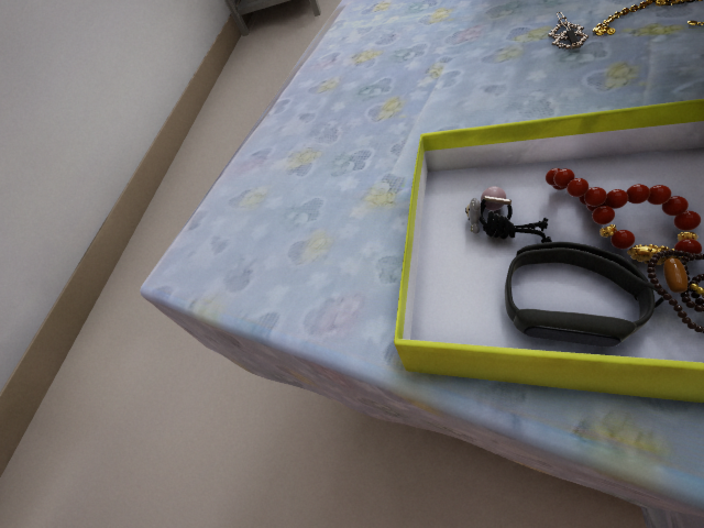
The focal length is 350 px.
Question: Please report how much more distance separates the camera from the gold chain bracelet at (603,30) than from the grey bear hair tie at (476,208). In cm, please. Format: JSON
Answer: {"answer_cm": 8.5}

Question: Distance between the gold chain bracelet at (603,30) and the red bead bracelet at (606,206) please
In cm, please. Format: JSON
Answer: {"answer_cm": 20.8}

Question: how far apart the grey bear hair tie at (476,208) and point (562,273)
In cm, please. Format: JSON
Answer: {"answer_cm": 6.0}

